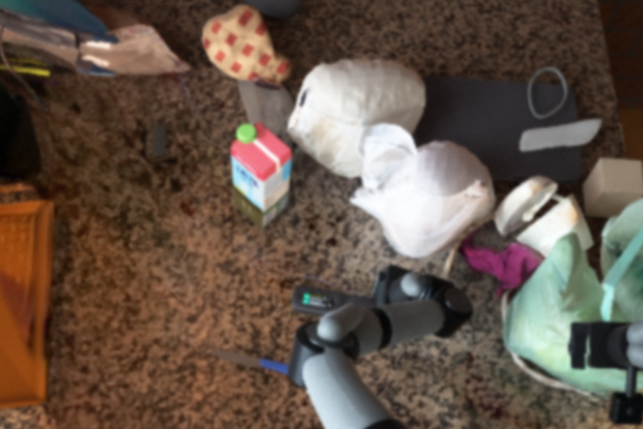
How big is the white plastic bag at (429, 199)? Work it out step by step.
Real span ≈ 24.2 cm
Edge pixels: (361, 178), (483, 216)
Apparent span = sqrt((483 - 361)^2 + (216 - 178)^2) = 128 px
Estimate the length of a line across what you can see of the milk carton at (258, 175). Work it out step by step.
Real span ≈ 10.1 cm
Edge pixels: (232, 175), (289, 175)
Apparent span = 289 - 232 = 57 px
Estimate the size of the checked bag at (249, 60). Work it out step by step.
Real span ≈ 17.0 cm
Edge pixels: (221, 15), (267, 88)
Apparent span = sqrt((267 - 221)^2 + (88 - 15)^2) = 86 px
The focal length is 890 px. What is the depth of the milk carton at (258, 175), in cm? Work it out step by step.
Depth = focal length * real span / apparent span = 890 * 10.1 / 57 = 157.7 cm
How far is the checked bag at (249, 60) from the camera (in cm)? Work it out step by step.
Depth = focal length * real span / apparent span = 890 * 17.0 / 86 = 175.9 cm
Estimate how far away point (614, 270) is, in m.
1.465
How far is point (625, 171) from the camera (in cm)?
166.0
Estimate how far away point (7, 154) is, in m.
1.708
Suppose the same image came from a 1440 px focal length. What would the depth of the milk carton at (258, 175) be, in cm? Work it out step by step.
Depth = focal length * real span / apparent span = 1440 * 10.1 / 57 = 255.2 cm
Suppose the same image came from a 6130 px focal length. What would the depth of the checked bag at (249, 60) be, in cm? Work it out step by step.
Depth = focal length * real span / apparent span = 6130 * 17.0 / 86 = 1211.7 cm
